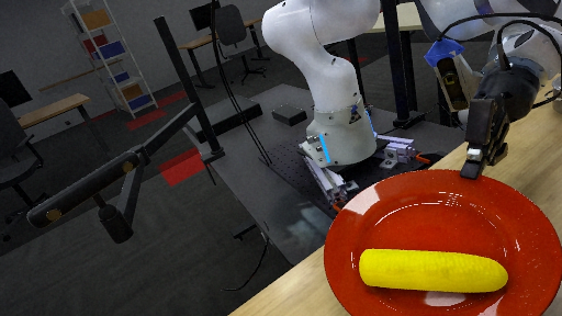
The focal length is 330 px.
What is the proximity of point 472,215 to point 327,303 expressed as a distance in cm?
22.4

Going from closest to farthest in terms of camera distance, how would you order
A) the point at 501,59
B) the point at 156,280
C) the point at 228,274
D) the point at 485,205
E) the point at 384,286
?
the point at 384,286, the point at 485,205, the point at 501,59, the point at 228,274, the point at 156,280

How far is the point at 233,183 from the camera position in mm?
1012

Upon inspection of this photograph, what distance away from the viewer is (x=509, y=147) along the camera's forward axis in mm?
621

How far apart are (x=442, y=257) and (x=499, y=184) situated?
14.5 centimetres

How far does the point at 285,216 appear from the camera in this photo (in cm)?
79.6

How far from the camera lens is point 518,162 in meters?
0.577

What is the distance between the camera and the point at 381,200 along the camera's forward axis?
1.610 feet

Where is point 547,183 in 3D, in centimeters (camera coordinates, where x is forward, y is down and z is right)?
(51.6, 4.1, 41.9)

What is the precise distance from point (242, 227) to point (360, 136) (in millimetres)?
1259

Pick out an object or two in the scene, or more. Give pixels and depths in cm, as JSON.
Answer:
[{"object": "yellow corn", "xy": [395, 266], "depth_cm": 36.6}]

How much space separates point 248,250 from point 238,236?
9.7 centimetres

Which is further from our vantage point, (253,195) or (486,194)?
(253,195)

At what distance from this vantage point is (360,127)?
78.0 cm

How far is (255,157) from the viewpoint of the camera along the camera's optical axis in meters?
1.125

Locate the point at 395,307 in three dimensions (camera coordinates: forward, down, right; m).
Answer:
(0.361, 0.165, 0.126)

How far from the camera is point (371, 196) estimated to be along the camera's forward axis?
1.636 ft

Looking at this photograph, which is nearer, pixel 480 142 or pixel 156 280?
pixel 480 142
